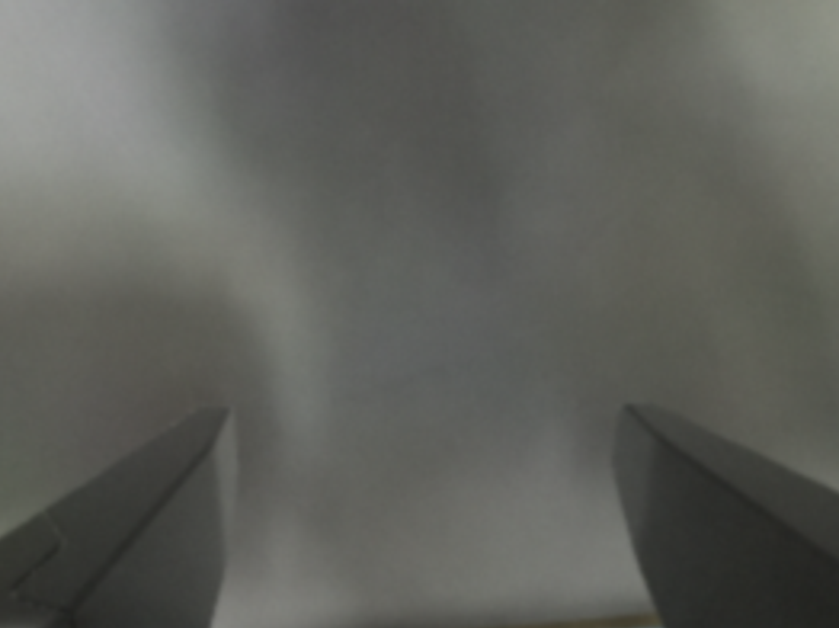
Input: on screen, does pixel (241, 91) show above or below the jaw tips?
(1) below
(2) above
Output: 2
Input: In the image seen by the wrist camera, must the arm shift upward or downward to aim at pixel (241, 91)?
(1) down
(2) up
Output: 2
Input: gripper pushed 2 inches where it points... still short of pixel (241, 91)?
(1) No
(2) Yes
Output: 1
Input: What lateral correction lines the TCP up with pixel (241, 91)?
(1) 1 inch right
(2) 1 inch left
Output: 2
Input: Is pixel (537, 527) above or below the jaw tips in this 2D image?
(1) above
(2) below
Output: 2
